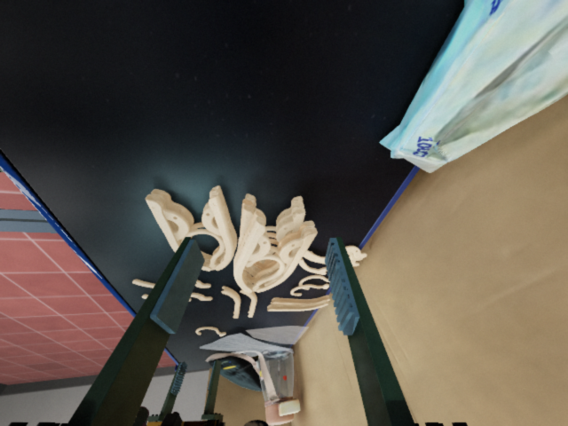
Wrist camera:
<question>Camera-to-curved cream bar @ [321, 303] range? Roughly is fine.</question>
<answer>0.40 meters.</answer>
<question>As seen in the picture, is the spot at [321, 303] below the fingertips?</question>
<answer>Yep.</answer>
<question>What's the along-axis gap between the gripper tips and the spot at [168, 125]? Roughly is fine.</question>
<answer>0.08 meters.</answer>
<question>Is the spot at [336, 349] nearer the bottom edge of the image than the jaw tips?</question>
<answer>Yep.</answer>
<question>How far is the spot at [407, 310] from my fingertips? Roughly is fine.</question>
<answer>0.23 meters.</answer>
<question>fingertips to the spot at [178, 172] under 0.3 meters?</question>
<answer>Yep.</answer>
